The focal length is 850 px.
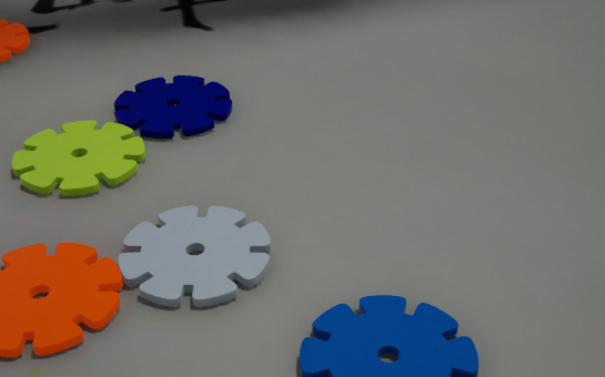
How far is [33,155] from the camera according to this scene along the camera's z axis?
219 millimetres

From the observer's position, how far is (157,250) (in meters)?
0.186

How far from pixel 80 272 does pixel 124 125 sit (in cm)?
6.1

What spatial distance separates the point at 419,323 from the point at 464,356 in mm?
12

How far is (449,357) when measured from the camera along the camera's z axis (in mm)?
159

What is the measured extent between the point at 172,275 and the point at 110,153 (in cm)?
5.3

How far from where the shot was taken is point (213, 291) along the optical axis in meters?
0.175

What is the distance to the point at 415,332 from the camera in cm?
16.4

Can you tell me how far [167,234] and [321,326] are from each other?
4.5cm

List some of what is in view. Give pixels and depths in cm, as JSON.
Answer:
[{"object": "white snowflake block", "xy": [164, 248], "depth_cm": 18.6}, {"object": "lime snowflake block", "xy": [34, 167], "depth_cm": 21.4}, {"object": "blue snowflake block", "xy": [159, 122], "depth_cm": 23.2}]

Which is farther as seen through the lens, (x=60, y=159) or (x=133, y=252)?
(x=60, y=159)

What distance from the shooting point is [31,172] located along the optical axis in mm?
212

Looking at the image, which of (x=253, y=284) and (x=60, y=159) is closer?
(x=253, y=284)

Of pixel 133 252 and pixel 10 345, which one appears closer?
pixel 10 345

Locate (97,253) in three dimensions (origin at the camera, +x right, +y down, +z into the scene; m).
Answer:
(-0.045, 0.014, 0.186)

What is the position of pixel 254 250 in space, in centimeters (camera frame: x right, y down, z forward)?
(-1.0, 1.4, 18.8)

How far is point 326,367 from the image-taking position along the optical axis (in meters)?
0.157

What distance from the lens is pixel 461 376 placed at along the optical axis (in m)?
0.157
